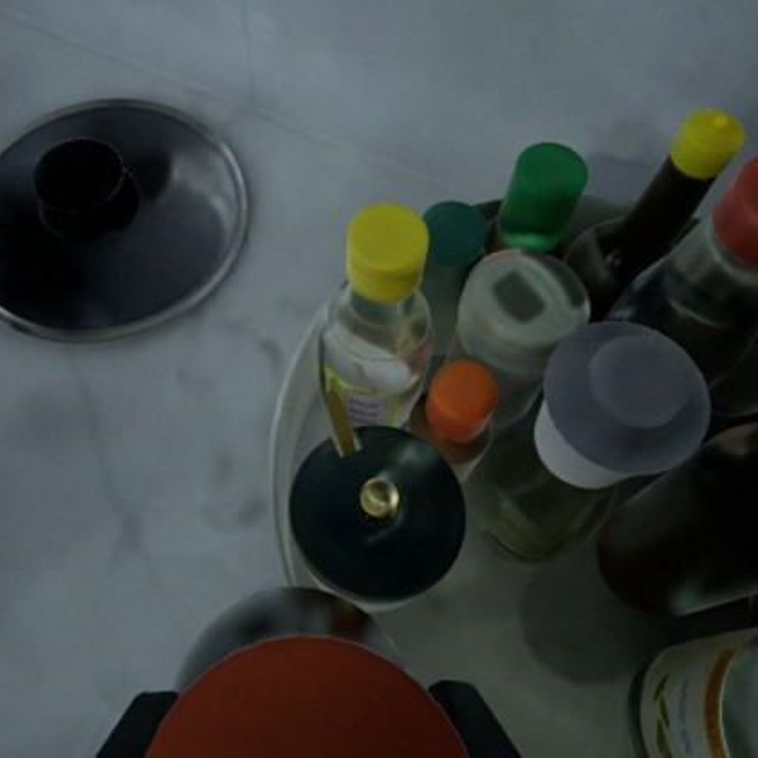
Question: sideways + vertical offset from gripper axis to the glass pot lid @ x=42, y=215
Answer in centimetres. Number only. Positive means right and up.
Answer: (-16.0, -6.7)

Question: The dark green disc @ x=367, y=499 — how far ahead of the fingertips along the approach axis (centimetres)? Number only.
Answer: 18.7

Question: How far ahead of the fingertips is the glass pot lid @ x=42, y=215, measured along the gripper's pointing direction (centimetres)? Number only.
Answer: 40.9

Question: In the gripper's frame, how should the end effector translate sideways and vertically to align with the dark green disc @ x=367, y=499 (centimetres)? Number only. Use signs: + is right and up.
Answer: (2.8, -11.3)

